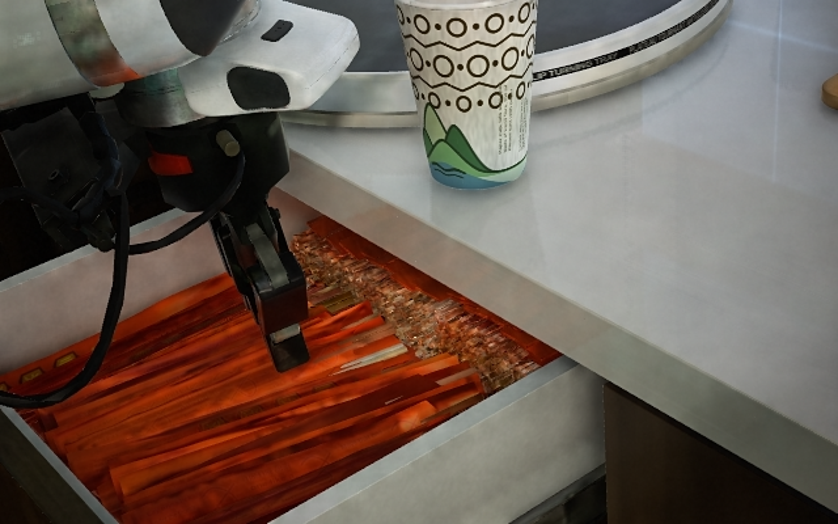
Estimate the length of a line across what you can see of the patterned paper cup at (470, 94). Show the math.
Actual span: about 6.9 cm
Edge pixels: (413, 94), (531, 94)
Span in pixels = 531 - 413 = 118 px
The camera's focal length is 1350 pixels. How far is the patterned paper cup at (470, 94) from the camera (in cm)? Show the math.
Depth = focal length * actual span / span in pixels = 1350 * 6.9 / 118 = 78.9 cm
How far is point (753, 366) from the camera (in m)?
0.63
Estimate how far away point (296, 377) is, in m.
0.89
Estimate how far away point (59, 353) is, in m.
0.93
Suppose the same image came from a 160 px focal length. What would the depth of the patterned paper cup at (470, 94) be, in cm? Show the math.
Depth = focal length * actual span / span in pixels = 160 * 6.9 / 118 = 9.4 cm
